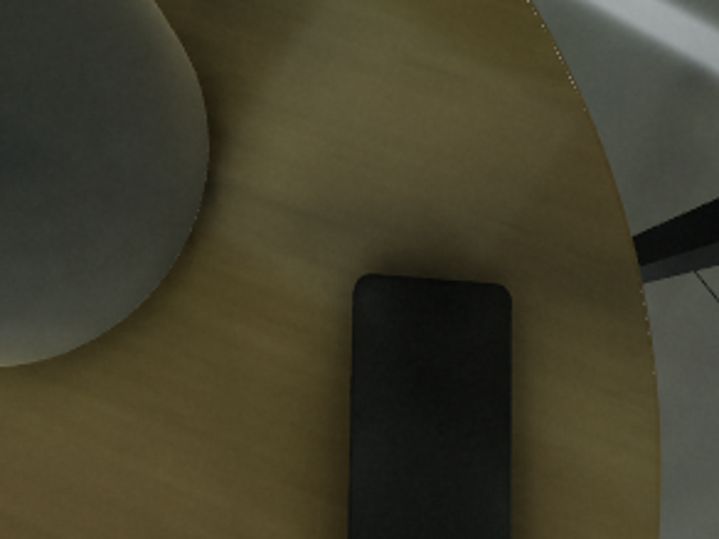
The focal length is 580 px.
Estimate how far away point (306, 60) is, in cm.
19.8
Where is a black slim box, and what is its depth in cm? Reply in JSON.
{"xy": [409, 404], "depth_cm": 17.1}
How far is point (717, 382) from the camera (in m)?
0.838
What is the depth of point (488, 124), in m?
0.192
